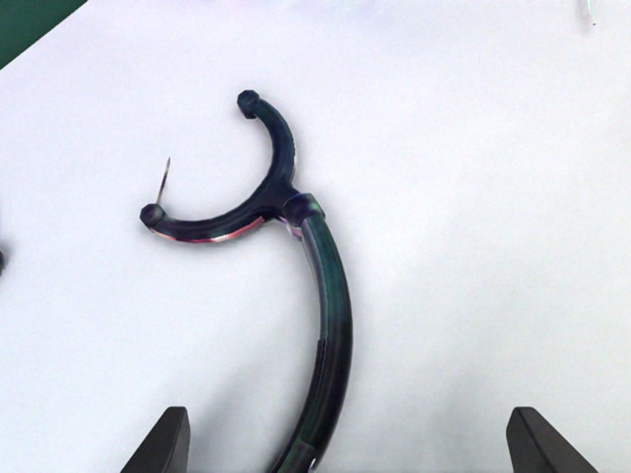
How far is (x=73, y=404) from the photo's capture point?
7.62 inches

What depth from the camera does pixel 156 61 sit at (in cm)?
24.4

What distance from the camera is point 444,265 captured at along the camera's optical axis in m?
0.215

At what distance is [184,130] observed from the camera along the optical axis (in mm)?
232

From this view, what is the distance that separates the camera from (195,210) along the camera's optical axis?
8.66 inches

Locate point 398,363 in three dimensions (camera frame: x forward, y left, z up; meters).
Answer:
(0.202, -0.031, -0.047)

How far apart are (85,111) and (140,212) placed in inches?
2.39

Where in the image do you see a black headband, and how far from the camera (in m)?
[315,420], 0.165 m

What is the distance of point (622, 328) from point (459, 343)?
0.062m

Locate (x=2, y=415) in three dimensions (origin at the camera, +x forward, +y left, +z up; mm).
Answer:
(191, 113, -65)

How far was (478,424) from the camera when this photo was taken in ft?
0.640

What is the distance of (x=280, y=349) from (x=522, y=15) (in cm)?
19.0

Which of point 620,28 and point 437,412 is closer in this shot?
point 437,412

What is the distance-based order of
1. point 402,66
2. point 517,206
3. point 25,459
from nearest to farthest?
point 25,459 < point 517,206 < point 402,66

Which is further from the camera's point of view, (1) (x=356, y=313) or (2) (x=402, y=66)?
(2) (x=402, y=66)

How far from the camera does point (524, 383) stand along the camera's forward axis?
20.1cm

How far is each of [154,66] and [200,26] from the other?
0.030 m

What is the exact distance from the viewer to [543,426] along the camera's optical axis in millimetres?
117
